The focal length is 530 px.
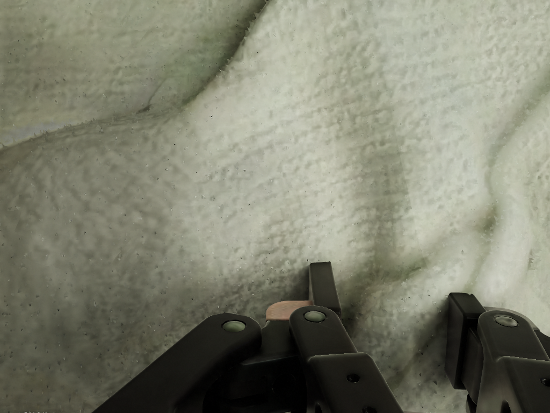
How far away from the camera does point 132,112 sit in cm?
14.8

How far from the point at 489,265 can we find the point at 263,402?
0.07 meters

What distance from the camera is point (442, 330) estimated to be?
14.4cm

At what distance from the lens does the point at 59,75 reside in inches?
6.44

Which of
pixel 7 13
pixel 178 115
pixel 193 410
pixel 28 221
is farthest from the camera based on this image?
pixel 7 13

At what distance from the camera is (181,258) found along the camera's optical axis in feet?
0.48

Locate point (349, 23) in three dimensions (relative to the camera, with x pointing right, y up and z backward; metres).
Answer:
(0.020, 0.048, -0.141)

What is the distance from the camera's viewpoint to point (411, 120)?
146 mm

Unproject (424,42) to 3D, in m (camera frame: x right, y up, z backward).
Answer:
(0.042, 0.045, -0.147)

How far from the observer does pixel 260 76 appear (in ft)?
0.47

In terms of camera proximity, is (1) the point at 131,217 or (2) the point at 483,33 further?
(2) the point at 483,33

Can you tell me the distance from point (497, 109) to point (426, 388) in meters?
0.08

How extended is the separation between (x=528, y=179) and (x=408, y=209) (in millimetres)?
39

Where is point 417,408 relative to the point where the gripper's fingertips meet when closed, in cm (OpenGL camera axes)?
(0.8, -3.1, 2.1)

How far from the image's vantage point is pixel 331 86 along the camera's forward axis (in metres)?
0.15

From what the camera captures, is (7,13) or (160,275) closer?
(160,275)

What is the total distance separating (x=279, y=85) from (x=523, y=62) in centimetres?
7.5

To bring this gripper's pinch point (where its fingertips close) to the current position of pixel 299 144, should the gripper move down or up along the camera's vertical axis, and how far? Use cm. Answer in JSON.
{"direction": "up", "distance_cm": 4.3}

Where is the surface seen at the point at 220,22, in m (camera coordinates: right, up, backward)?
(-0.017, 0.057, -0.164)

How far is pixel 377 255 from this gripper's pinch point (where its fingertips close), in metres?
0.02

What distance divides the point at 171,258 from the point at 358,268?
0.187 ft

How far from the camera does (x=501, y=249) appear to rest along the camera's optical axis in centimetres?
14.4

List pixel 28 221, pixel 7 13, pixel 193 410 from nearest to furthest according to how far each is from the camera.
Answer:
1. pixel 193 410
2. pixel 28 221
3. pixel 7 13

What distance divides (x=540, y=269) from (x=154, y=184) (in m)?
0.12

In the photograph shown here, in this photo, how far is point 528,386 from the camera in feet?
0.30

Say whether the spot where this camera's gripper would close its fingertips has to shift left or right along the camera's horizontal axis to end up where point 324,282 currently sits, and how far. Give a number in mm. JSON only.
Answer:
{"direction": "left", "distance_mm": 18}
